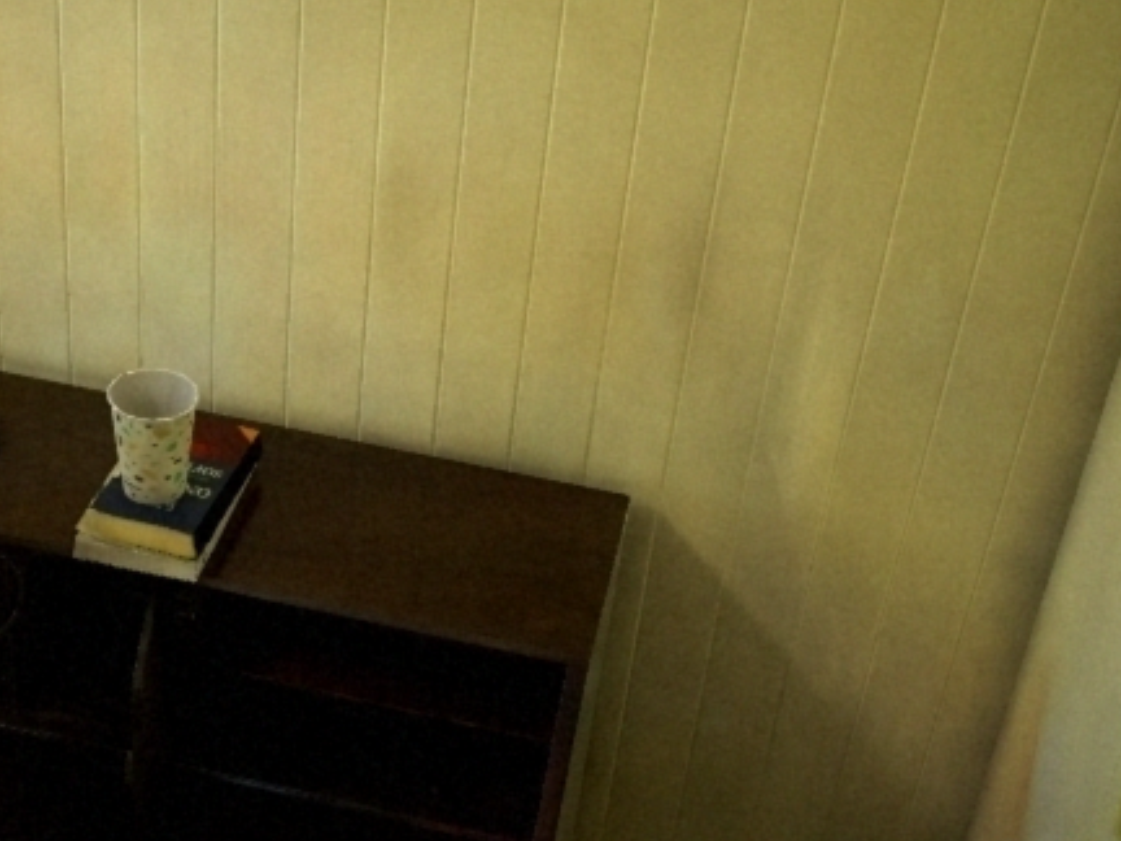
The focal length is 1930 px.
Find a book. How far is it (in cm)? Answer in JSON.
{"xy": [219, 439], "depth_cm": 197.2}
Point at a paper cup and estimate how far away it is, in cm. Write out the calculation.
Location: (151, 473)
Edge pixels: (153, 369), (153, 503)
Size in the image = 503 - 369 = 134 px
True size ~ 13.0 cm
Depth = focal length * true size / size in the image = 1930 * 13.0 / 134 = 187.2 cm
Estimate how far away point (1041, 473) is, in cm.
192.6
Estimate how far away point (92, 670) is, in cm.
210.5
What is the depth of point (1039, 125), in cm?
173.8
